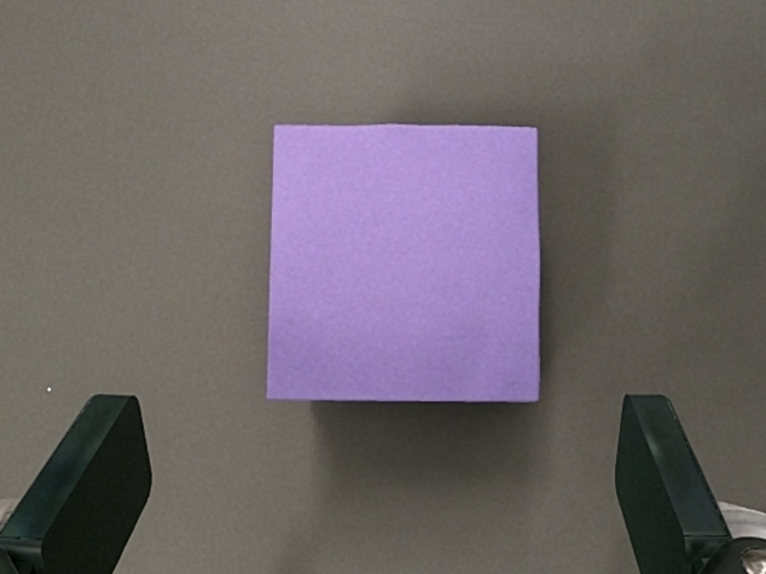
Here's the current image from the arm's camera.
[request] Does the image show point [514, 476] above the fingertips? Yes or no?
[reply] No.
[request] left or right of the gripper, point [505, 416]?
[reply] From what I can see, right.
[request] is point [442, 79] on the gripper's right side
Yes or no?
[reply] Yes.
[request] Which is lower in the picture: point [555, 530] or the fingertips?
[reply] In the picture, point [555, 530] appears lower than the fingertips.
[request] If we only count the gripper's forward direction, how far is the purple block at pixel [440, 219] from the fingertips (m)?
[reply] 0.040 metres ahead.
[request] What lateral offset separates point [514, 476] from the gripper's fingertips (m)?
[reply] 0.031 metres to the right, roughly.
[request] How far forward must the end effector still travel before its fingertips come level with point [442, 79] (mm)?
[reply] About 121 millimetres, forward only.
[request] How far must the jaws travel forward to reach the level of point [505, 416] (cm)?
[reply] Still 6.3 centimetres.
